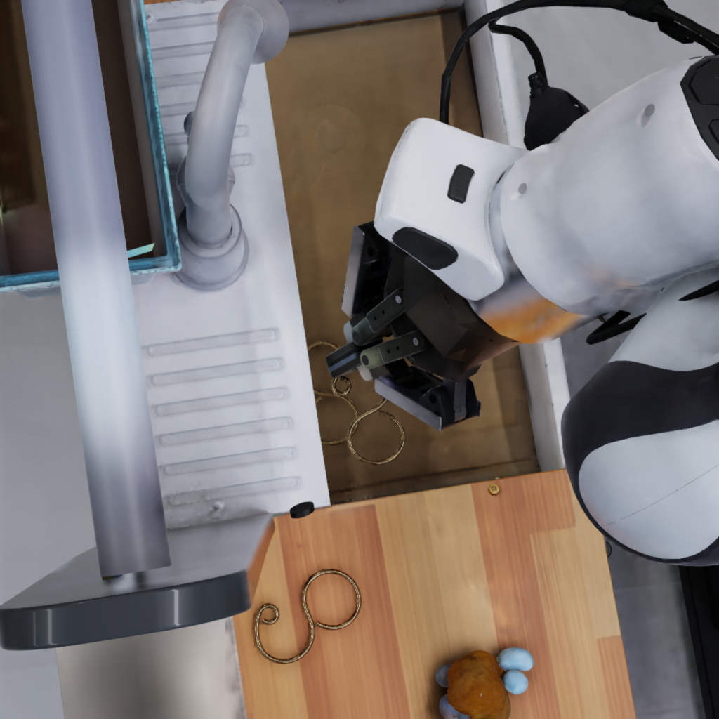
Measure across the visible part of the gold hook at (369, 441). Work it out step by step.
Actual span ≈ 3.6 cm
Opposite edges: (352, 454), (399, 421)
Span in pixels = √((399 − 352)² + (454 − 421)²) = 57 px
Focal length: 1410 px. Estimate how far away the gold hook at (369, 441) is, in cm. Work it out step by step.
Depth = focal length × actual span ÷ span in pixels = 1410 × 3.6 ÷ 57 = 89.1 cm
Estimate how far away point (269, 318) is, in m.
0.867
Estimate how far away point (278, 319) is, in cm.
86.7
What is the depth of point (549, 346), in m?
0.894
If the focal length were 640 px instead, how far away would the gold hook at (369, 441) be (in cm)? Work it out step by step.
Depth = focal length × actual span ÷ span in pixels = 640 × 3.6 ÷ 57 = 40.4 cm
